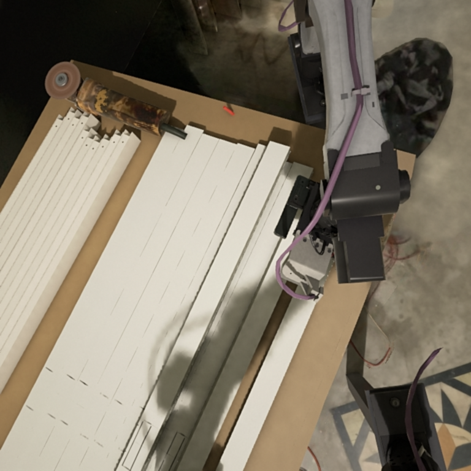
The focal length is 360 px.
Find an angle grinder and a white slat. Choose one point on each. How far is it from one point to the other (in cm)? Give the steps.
Angle grinder: at (150, 121), depth ≈ 78.6 cm
White slat: at (144, 310), depth ≈ 72.1 cm
Difference across the image ≈ 40.0 cm
Depth difference = 78.6 − 72.1 = 6.5 cm
Straight-line distance = √(difference across the image² + depth difference²) = √(40.0² + 6.5²) = 40.5 cm
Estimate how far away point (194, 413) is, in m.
0.655
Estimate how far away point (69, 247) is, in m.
0.770
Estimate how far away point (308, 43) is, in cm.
60.4
